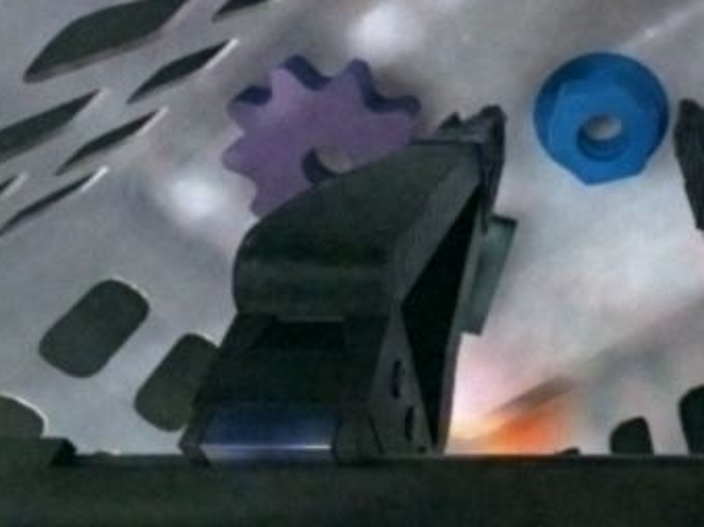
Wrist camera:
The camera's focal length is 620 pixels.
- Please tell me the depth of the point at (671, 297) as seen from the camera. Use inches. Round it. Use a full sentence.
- The point at (671, 297) lies at roughly 7 in from the camera.
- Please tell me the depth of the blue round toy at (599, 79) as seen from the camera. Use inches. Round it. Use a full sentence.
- The blue round toy at (599, 79) lies at roughly 5 in from the camera.
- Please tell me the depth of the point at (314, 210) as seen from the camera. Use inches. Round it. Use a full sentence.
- The point at (314, 210) lies at roughly 4 in from the camera.
